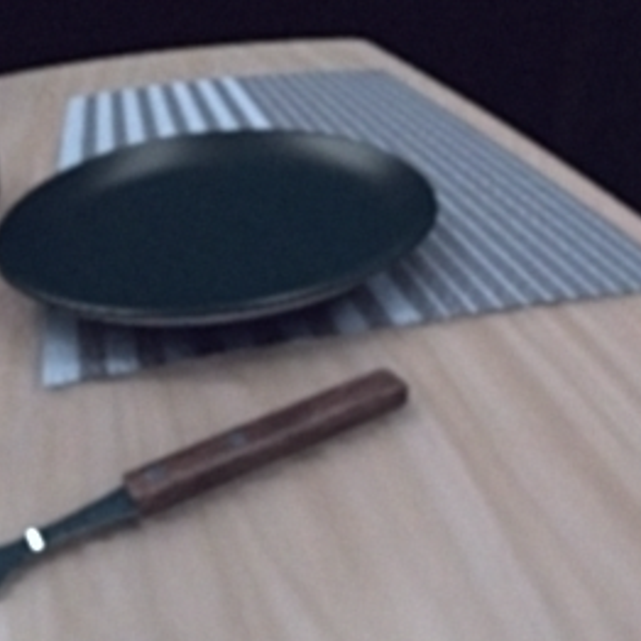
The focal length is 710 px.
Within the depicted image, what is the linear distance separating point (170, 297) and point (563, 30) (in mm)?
1757

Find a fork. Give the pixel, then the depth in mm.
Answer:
(353, 402), 229 mm

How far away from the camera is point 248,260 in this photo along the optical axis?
312 millimetres

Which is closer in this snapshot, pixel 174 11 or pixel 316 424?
pixel 316 424

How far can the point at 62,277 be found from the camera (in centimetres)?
30.2

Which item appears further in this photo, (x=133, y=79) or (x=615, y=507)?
(x=133, y=79)

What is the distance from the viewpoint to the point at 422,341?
27.9 cm

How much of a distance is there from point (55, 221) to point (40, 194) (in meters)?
0.021

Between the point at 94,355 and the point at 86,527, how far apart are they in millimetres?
92

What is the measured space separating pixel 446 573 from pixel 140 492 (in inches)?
3.51

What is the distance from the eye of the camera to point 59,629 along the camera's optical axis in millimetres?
168

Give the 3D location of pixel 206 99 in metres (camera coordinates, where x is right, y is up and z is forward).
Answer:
(-0.099, 0.188, 0.585)

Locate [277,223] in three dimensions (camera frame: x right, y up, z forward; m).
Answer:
(-0.021, 0.047, 0.344)

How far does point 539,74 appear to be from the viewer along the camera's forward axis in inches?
69.95

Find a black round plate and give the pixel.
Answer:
[123,260]

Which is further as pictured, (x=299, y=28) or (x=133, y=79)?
(x=299, y=28)

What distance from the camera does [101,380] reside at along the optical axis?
0.260 metres

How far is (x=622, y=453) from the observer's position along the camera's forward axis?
0.222m

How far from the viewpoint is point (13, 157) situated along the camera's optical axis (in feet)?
1.603
